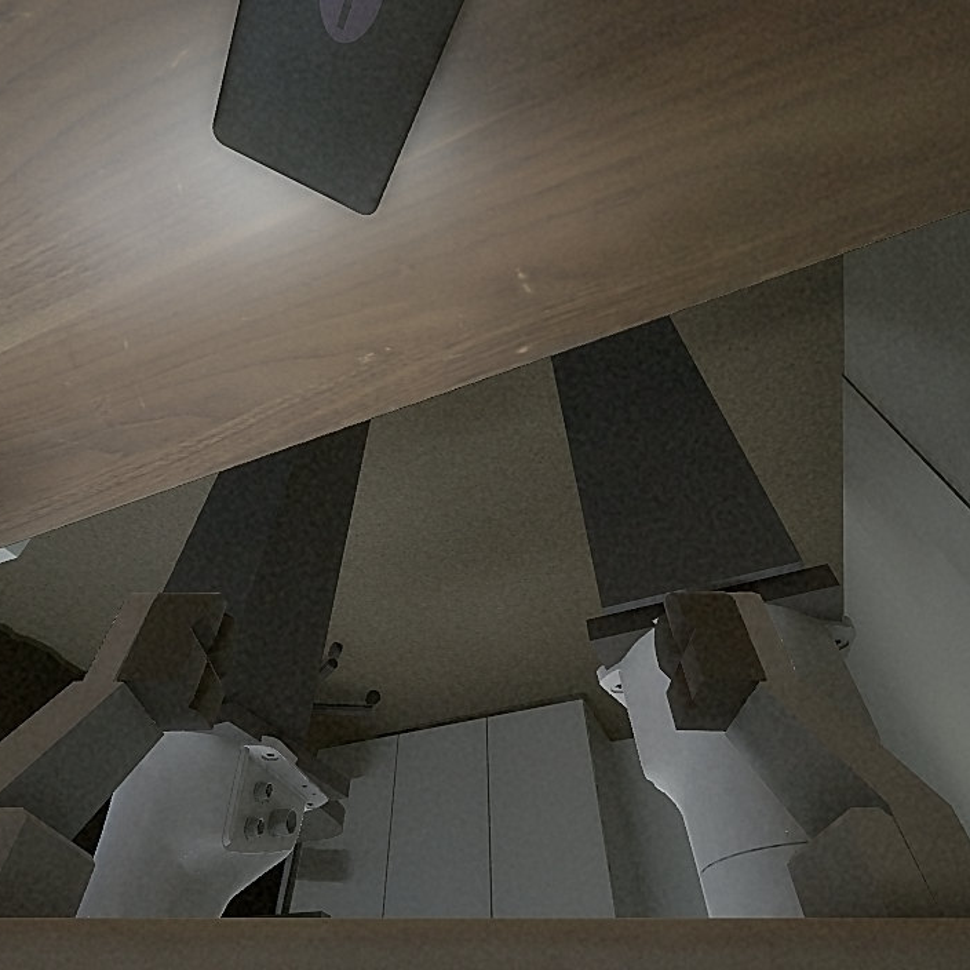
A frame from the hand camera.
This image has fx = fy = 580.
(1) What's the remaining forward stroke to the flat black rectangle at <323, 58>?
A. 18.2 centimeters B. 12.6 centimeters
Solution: A
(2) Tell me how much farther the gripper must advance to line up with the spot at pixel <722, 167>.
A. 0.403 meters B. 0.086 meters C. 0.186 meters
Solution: C
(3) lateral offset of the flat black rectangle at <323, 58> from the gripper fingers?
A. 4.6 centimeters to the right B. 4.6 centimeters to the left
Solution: B
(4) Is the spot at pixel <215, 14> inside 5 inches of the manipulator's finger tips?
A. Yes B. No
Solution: B
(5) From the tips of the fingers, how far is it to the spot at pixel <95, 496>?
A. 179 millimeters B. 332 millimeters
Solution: B
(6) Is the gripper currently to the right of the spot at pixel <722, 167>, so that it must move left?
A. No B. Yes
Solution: A
